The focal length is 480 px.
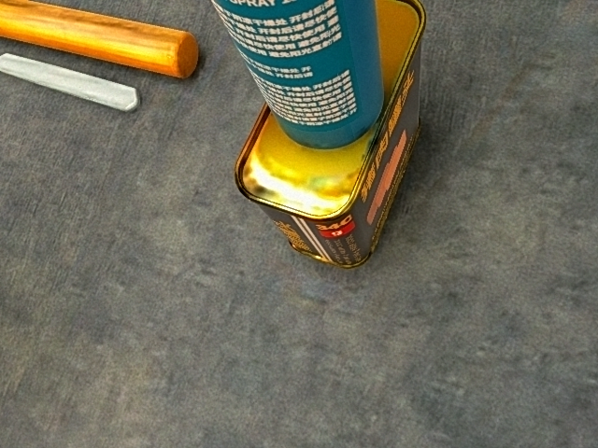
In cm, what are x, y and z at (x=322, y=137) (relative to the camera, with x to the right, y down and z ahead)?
(0.8, -2.9, 16.2)

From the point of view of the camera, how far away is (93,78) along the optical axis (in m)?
0.31

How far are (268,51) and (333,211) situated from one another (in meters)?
0.07

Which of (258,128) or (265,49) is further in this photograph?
(258,128)

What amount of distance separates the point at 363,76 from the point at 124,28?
0.666 feet

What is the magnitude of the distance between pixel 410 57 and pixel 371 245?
0.317 feet

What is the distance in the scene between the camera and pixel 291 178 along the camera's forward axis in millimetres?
175

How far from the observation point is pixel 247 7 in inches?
4.09

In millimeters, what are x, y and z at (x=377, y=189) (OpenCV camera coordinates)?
(34, -15, 206)

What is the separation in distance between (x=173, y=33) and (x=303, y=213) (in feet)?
0.56

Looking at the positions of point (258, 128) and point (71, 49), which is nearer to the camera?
point (258, 128)

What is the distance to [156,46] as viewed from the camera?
0.28m

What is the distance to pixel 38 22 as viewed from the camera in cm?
30.1

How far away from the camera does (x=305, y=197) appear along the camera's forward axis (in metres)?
0.17

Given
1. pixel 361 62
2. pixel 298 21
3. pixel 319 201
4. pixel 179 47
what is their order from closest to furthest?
pixel 298 21, pixel 361 62, pixel 319 201, pixel 179 47

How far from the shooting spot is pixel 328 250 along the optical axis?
0.718ft

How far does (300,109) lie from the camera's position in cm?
14.5
